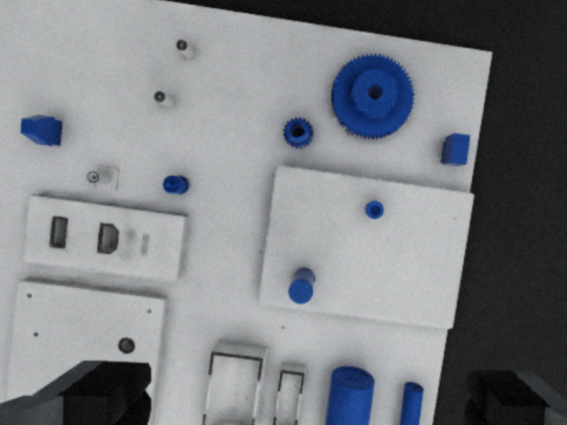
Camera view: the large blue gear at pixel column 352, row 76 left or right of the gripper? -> Right.
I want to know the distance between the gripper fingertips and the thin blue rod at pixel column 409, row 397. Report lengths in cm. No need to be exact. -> 22 cm.
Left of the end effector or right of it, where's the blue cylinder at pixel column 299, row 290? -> Left.
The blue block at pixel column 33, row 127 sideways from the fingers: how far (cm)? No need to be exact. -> 20 cm to the left.
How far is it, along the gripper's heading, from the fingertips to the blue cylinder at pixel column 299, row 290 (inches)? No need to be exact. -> 5 in.
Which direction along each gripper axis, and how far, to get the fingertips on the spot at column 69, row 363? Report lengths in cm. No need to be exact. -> 19 cm to the left, 8 cm down, 18 cm forward.
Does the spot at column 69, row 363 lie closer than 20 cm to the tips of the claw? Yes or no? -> No.
